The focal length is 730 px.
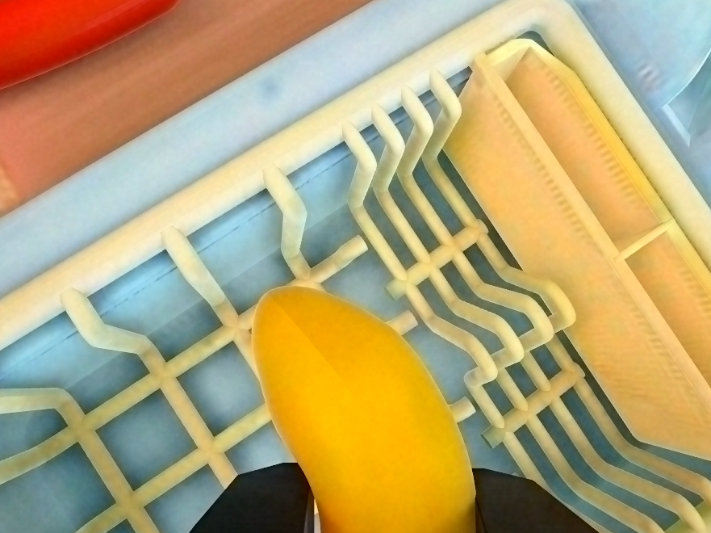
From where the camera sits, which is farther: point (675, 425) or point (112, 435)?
point (112, 435)

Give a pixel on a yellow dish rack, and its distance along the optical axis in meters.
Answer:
(616, 260), 0.166 meters

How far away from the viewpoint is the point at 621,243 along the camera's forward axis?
0.176m

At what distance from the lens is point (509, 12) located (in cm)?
16.9

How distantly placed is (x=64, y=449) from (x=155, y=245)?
0.255 ft

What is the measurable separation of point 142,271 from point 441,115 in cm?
7.7

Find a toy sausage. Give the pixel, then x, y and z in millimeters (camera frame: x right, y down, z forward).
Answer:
[102, 13], at (-79, -79, 226)

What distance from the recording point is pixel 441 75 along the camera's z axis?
166mm

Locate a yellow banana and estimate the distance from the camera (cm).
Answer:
(394, 513), 11.6 cm

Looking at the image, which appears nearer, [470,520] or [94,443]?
[470,520]

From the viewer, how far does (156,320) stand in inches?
7.78

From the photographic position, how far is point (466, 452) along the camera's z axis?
0.127 metres

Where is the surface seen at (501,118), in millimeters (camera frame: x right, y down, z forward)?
(34, -35, 172)

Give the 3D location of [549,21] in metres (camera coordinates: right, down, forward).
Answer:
(0.045, -0.057, 0.170)

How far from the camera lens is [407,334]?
0.721 feet

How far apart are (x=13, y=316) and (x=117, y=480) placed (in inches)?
2.65

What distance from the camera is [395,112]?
171 mm

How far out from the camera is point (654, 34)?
16.7 cm

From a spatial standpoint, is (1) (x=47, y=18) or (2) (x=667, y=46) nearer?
(2) (x=667, y=46)

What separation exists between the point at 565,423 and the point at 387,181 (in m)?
0.082
